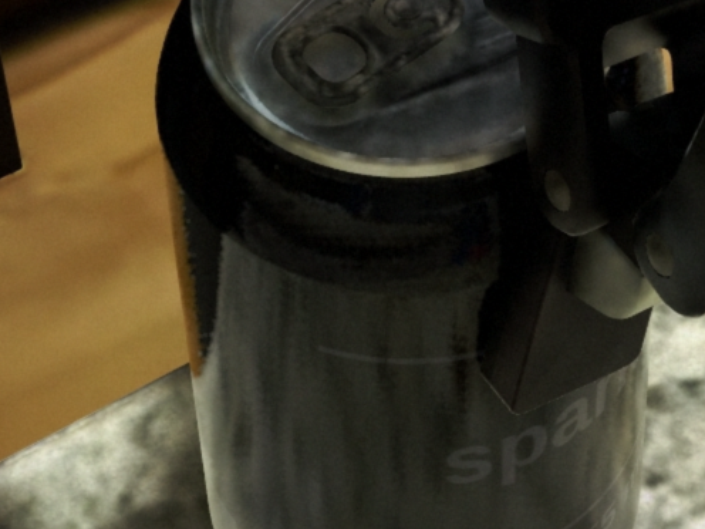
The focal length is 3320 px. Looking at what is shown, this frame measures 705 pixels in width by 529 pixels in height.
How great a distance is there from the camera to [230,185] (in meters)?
0.411

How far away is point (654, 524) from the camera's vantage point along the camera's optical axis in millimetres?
510

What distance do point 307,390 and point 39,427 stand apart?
1119mm

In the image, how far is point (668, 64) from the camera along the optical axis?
1652 mm

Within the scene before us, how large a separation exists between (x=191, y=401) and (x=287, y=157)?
0.418ft

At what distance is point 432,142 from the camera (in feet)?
1.331

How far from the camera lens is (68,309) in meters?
1.579

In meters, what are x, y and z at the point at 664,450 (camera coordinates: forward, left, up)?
(0.518, -0.049, -0.029)

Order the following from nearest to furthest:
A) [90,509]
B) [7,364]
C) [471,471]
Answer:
[471,471] < [90,509] < [7,364]

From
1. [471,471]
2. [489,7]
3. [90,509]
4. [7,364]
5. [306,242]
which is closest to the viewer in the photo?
[489,7]

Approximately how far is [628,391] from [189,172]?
77 millimetres

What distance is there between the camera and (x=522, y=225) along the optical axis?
1.319 feet

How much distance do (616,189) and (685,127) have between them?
1.1cm

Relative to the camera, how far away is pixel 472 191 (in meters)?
0.403

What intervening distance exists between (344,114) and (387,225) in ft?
0.051

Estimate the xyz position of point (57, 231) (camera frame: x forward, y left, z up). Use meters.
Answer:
(1.606, 0.142, 0.016)

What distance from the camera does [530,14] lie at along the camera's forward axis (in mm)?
372

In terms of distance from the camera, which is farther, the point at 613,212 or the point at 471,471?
the point at 471,471

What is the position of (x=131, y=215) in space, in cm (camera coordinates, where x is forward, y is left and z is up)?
(161.0, 10.7, 2.4)

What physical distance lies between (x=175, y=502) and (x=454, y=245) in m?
0.123

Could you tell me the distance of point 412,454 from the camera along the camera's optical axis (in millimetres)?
440

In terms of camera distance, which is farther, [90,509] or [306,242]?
[90,509]

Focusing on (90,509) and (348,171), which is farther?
(90,509)
